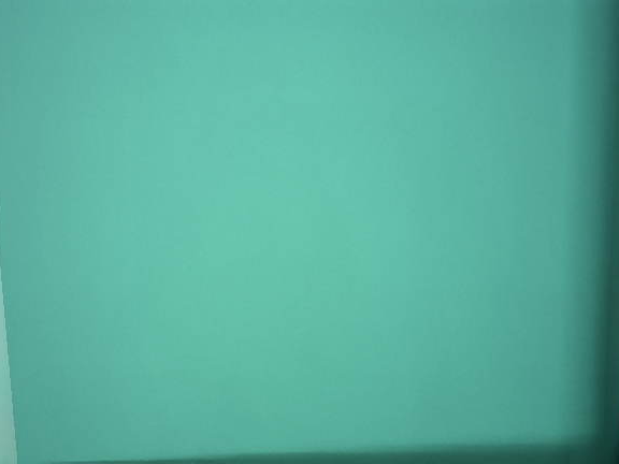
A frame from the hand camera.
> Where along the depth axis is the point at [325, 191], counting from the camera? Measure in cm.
8.7 cm or so.
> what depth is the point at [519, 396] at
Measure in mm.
92 mm or so.
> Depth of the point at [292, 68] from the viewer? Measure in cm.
The camera is 8.5 cm from the point at [292, 68].
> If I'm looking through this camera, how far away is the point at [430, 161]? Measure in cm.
Close to 8.7 cm.
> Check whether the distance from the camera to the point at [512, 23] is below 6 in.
yes
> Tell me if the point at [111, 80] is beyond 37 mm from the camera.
yes
